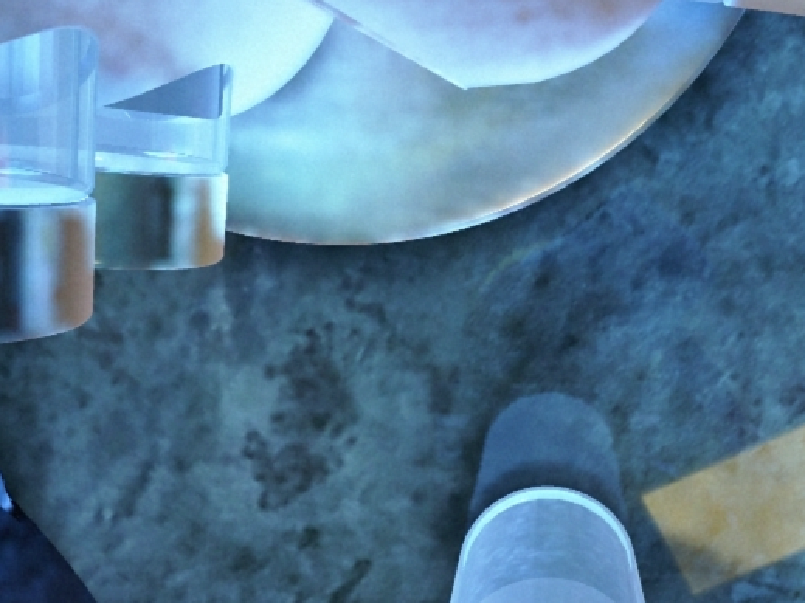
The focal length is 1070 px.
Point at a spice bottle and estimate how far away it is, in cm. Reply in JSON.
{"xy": [563, 551], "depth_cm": 21.3}
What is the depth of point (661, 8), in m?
0.22
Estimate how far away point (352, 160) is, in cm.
22.3
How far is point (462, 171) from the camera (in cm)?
22.4
